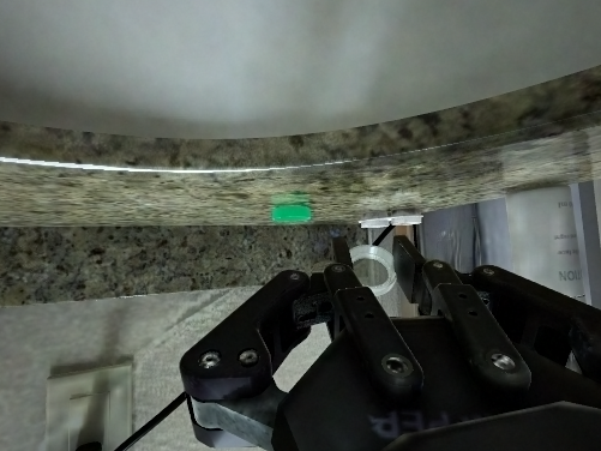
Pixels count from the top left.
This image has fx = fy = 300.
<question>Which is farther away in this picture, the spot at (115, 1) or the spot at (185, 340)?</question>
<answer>The spot at (185, 340) lies farther out.</answer>
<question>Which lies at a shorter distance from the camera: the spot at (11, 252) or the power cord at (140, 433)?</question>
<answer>The power cord at (140, 433) sits closer.</answer>
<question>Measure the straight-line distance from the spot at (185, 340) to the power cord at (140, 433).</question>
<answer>Around 11.6cm, point to point.</answer>
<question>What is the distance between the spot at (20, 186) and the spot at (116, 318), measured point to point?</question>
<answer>23.6cm or so.</answer>
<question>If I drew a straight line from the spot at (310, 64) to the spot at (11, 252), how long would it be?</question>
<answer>The distance is about 33.7cm.</answer>
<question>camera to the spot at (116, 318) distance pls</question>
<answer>It's roughly 33.8cm from the lens.</answer>
